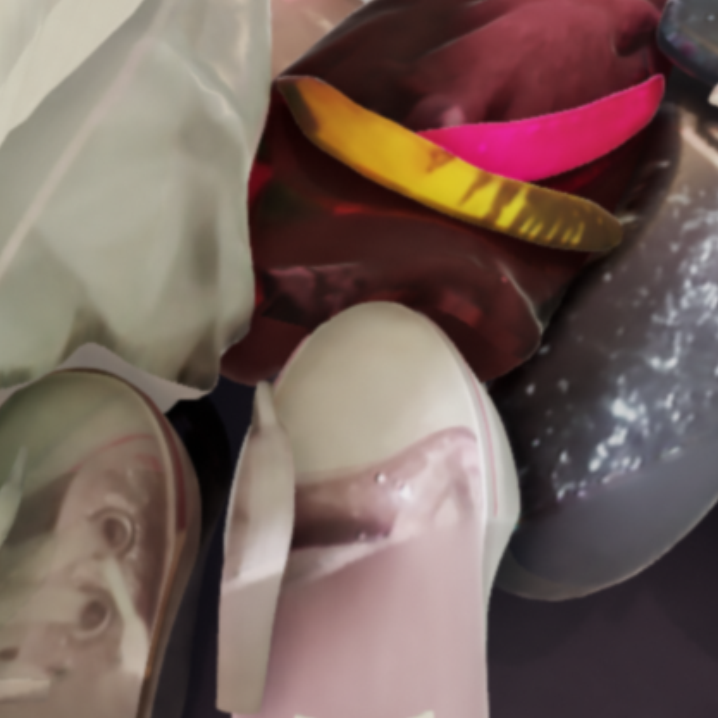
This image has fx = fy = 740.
The direct distance between the surface at column 684, row 520 and the surface at column 257, row 434 works out to 8.9 cm.
The z-distance from the camera to the surface at column 300, row 393 is 13.6 cm.
In this image, the depth of the surface at column 210, row 271 is roughly 14.6 cm.
Along the camera's viewing axis, the surface at column 33, row 629 is 13.3 cm out.
From where the picture was taken, the surface at column 689, row 302 is about 14.6 cm away.
Of the surface at column 684, row 520 and the surface at column 257, row 434, the more distant from the viewpoint is the surface at column 684, row 520.
The surface at column 410, row 307 has a depth from the camera of 14.2 cm.
